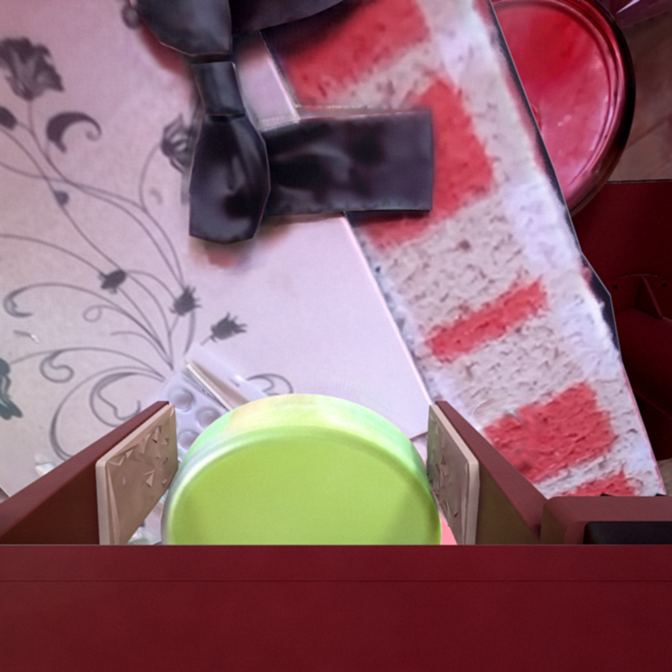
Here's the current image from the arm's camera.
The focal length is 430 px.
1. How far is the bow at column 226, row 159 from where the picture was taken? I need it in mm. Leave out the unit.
215
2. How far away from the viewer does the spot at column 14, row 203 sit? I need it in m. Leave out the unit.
0.234
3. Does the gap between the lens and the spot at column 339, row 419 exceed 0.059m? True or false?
true
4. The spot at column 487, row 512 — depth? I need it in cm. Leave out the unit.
8.4
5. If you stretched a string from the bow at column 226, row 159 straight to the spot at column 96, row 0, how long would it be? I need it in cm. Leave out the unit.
9.1
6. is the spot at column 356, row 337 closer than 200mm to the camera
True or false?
false
